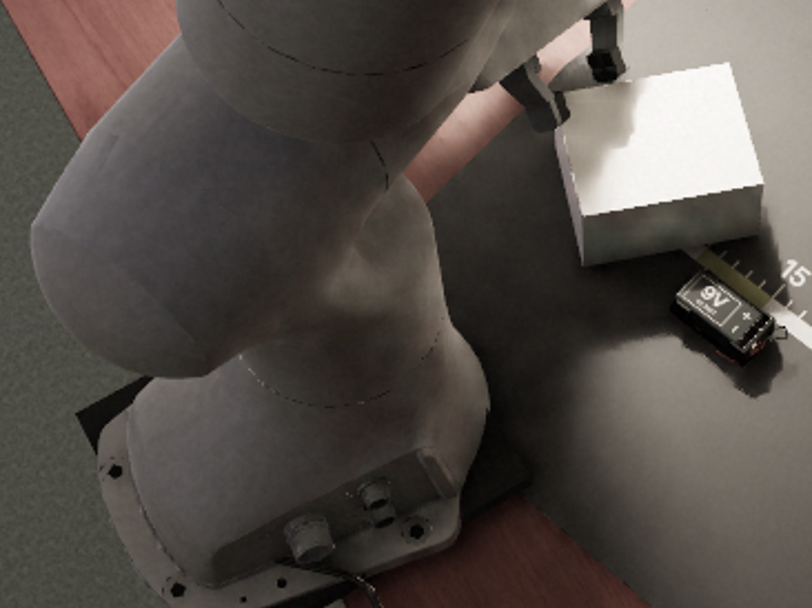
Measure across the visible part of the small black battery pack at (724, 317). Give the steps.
Physical size ≈ 5.7 cm
Edges: (685, 284), (760, 348)
Apparent size = sqrt((760 - 685)^2 + (348 - 284)^2) = 99 px
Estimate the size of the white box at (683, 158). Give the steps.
Physical size ≈ 11.4 cm
Edges: (563, 181), (753, 146)
Apparent size = sqrt((753 - 563)^2 + (181 - 146)^2) = 193 px
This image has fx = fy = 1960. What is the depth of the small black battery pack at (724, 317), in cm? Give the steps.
Depth = focal length * physical size / apparent size = 1960 * 5.7 / 99 = 112.8 cm
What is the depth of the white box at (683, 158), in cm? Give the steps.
Depth = focal length * physical size / apparent size = 1960 * 11.4 / 193 = 115.8 cm
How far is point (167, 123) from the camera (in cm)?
77.1
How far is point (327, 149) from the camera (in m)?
0.784
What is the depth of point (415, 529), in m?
1.079
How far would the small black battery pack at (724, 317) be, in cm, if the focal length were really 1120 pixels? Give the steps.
Depth = focal length * physical size / apparent size = 1120 * 5.7 / 99 = 64.5 cm
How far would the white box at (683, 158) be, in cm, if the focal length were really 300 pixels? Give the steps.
Depth = focal length * physical size / apparent size = 300 * 11.4 / 193 = 17.7 cm
